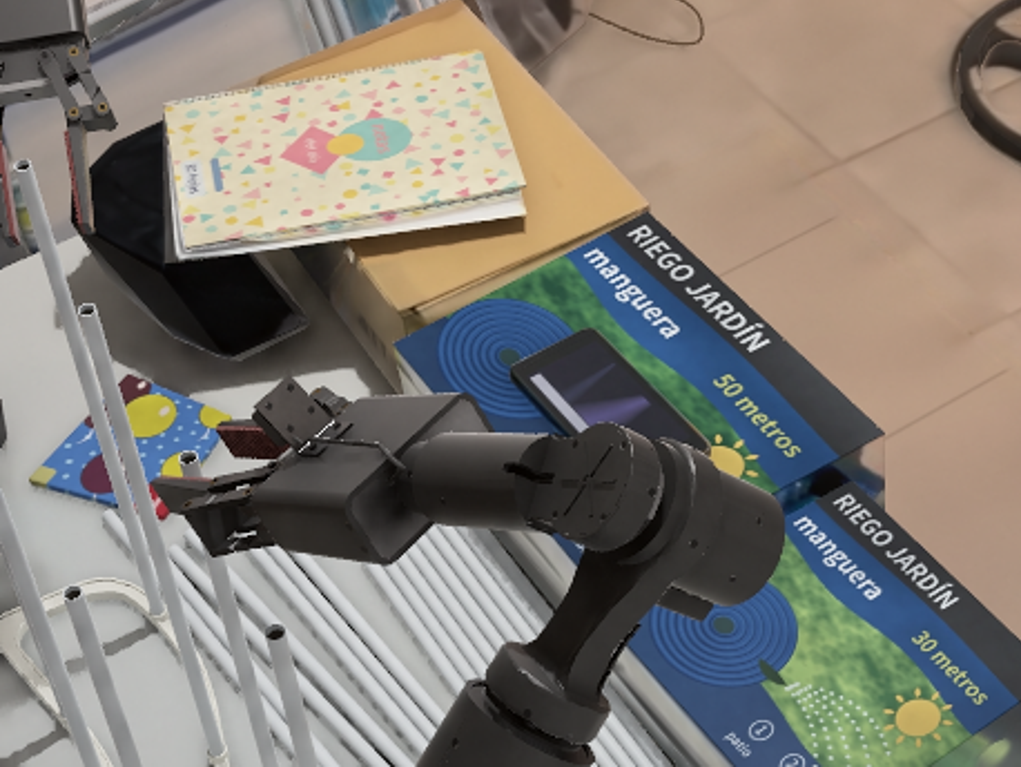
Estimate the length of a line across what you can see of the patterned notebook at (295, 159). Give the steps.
Actual size ≈ 30.2 cm
Endpoints: (163, 178), (507, 131)
Apparent size = √((507 − 163)² + (178 − 131)²) = 347 px
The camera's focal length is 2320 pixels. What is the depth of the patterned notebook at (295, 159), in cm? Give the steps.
Distance from the camera = focal length × actual size ÷ apparent size = 2320 × 30.2 ÷ 347 = 201.9 cm
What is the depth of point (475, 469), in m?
1.099
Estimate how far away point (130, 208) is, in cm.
200.9
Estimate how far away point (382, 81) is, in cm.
210.1
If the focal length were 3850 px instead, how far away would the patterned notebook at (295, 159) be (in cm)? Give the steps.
Distance from the camera = focal length × actual size ÷ apparent size = 3850 × 30.2 ÷ 347 = 335.1 cm
